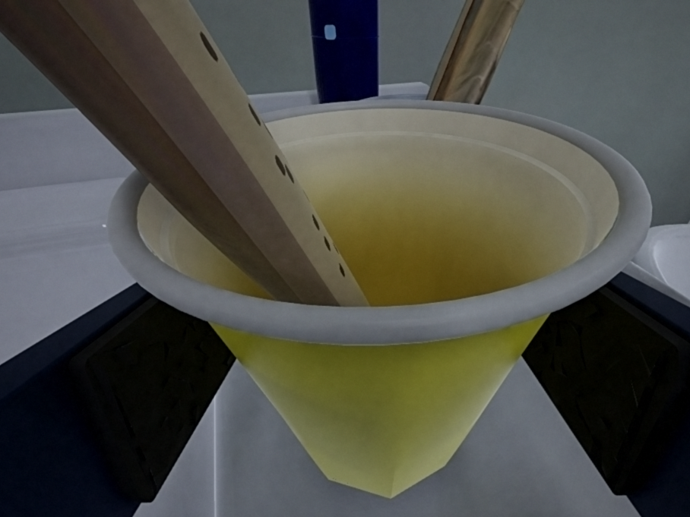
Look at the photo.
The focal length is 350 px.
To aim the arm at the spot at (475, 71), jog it 5 cm to the right and 6 cm up.
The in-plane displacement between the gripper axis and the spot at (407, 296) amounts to 1 cm to the right and 1 cm down.
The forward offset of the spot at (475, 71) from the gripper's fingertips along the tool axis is 13 cm.
